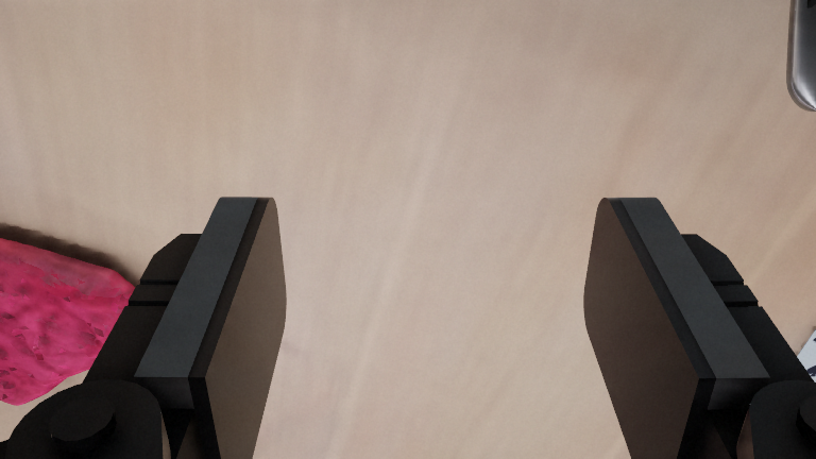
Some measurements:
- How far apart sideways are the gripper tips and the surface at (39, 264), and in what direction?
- Probably 19 centimetres left.
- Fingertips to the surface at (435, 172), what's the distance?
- 25 centimetres in a straight line.
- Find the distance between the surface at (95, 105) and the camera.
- I'd say 33 centimetres.
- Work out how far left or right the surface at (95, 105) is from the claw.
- 14 centimetres left or so.
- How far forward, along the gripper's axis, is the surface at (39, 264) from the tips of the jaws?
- Close to 22 centimetres.
